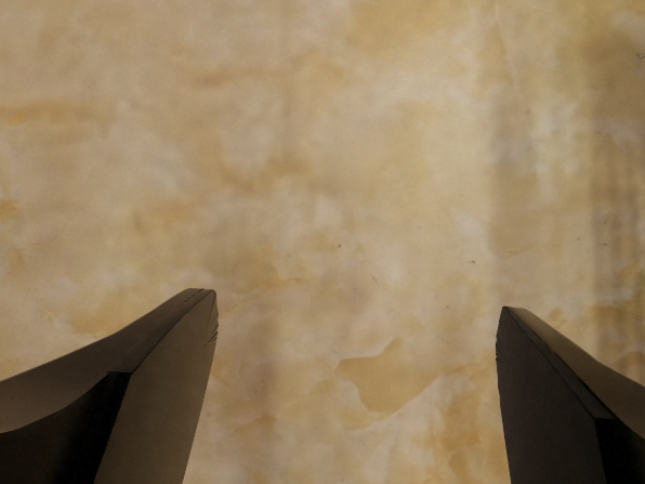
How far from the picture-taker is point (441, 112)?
1.096 feet

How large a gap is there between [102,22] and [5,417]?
0.33m

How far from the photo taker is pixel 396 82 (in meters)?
0.34

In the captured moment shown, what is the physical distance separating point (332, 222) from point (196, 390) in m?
0.19

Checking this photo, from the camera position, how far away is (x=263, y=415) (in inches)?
11.63

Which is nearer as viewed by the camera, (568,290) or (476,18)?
(568,290)

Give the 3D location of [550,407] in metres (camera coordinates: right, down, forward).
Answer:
(0.035, 0.025, 0.106)

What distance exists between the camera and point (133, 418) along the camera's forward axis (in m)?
0.10

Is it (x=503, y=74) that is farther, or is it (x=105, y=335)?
(x=503, y=74)

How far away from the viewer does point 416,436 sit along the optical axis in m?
0.29

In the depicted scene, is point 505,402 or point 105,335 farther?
point 105,335

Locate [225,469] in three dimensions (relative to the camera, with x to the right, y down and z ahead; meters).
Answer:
(-0.041, 0.095, 0.290)

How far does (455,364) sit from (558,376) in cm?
20.0

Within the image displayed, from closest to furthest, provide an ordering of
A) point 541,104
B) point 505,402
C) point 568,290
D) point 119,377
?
1. point 119,377
2. point 505,402
3. point 568,290
4. point 541,104

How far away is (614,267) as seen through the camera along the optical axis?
306 millimetres

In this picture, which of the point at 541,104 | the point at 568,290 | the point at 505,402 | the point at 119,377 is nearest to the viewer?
the point at 119,377

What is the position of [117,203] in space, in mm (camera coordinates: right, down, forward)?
(-98, -19, 329)

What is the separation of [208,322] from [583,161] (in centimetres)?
23.8

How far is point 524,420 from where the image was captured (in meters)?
0.12

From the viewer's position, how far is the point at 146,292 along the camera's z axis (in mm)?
315

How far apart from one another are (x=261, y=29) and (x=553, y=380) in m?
0.29

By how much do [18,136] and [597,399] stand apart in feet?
1.06

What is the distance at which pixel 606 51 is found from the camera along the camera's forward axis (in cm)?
33.9
